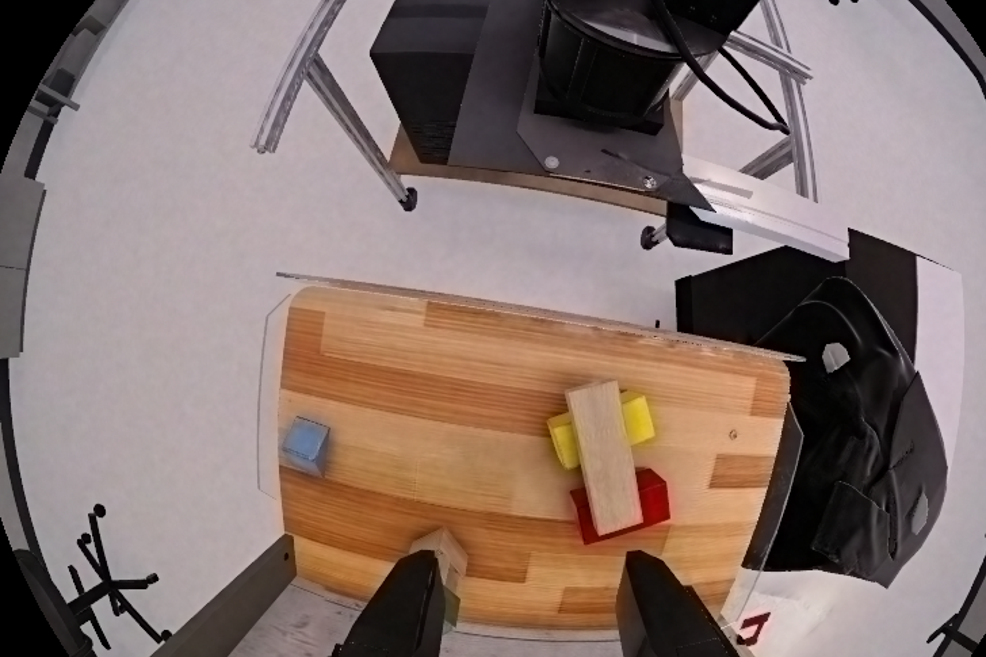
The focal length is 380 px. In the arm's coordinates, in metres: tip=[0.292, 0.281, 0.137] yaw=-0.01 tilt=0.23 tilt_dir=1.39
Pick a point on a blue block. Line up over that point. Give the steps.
Blue block: at (306, 447)
Where the gripper would land: (516, 446)
Offset right in the image ≈ -0.144 m
Offset up in the image ≈ -0.002 m
Image right, in the arm's axes = (cos(yaw), sin(yaw)) = (cos(-0.01), sin(-0.01)) = (1.000, -0.010)
Image up, in the arm's axes = (-sin(yaw), cos(yaw)) = (0.010, 1.000)
Move = offset right * image right + offset up * image up = -0.144 * (1.000, -0.010) + (-0.002) * (0.010, 1.000) = (-0.144, -0.001) m
New position = tip + move = (0.292, 0.281) + (-0.144, -0.001) = (0.148, 0.280) m
Length of the move = sqrt((-0.144)^2 + (-0.001)^2) = 0.144 m
Already lined up (within 0.02 m)? 0.144 >= 0.02, so no
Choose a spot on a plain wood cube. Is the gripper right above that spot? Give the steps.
Plain wood cube: at (440, 538)
Where the gripper would land: (516, 446)
Offset right in the image ≈ -0.051 m
Offset up in the image ≈ -0.062 m
Image right, in the arm's axes = (cos(yaw), sin(yaw)) = (cos(-0.01), sin(-0.01)) = (1.000, -0.010)
Image up, in the arm's axes = (-sin(yaw), cos(yaw)) = (0.010, 1.000)
Move = offset right * image right + offset up * image up = -0.051 * (1.000, -0.010) + (-0.062) * (0.010, 1.000) = (-0.052, -0.061) m
New position = tip + move = (0.292, 0.281) + (-0.052, -0.061) = (0.240, 0.220) m
Length of the move = sqrt((-0.052)^2 + (-0.061)^2) = 0.080 m
Lined up (within 0.02 m)? 0.080 >= 0.02, so no
